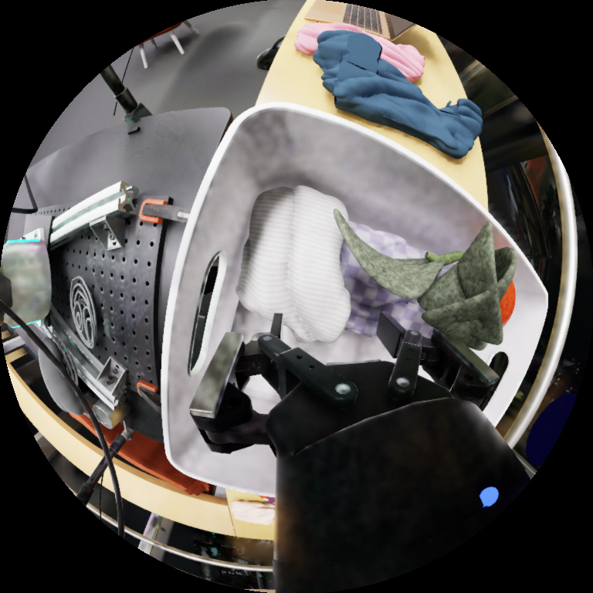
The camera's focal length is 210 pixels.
Lining up with the blue cloth at pixel <349, 69> — what's the left/right and up/down move for the gripper?
Options: right 5 cm, down 33 cm | right 5 cm, up 33 cm | left 5 cm, down 33 cm | left 5 cm, up 33 cm
right 5 cm, up 33 cm

Need the left-right offset of the white knit cloth at pixel <297, 226> wrt the fingertips.
Options: left 3 cm | right 3 cm
left 3 cm

According to the camera on the gripper, do we move up or down to point at the white knit cloth at pixel <297, 226>?
Options: down | up
up

To grab the spot at pixel <153, 414>, do I steer left or right?
Options: left | right
left

